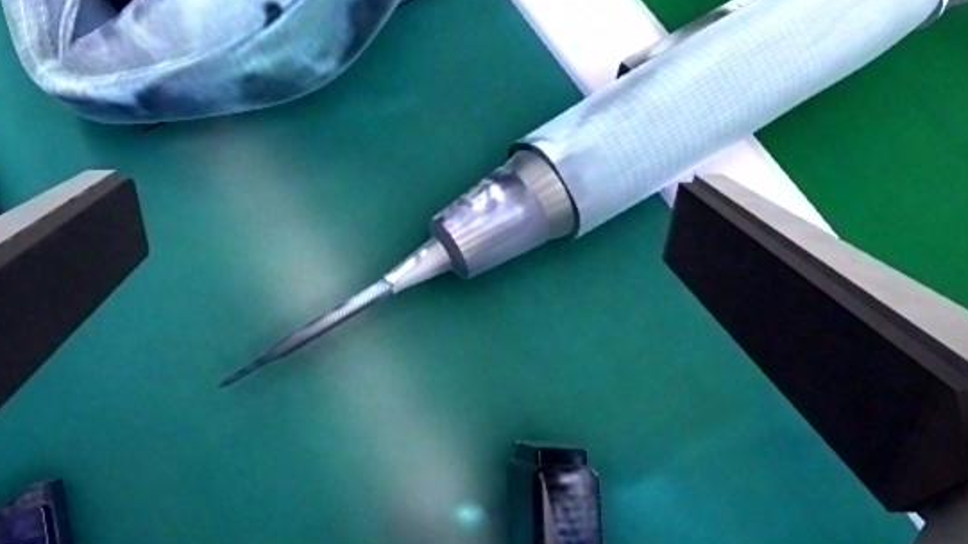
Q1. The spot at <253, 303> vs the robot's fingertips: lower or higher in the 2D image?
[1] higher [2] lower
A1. 2

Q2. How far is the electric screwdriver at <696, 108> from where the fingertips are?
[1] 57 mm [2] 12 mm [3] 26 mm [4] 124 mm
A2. 4

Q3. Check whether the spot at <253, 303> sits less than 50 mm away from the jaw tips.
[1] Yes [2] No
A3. 2

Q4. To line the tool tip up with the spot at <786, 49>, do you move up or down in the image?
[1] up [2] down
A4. 1

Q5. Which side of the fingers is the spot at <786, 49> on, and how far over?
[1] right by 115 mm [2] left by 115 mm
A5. 1

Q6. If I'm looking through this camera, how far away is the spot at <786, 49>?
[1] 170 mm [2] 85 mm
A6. 1

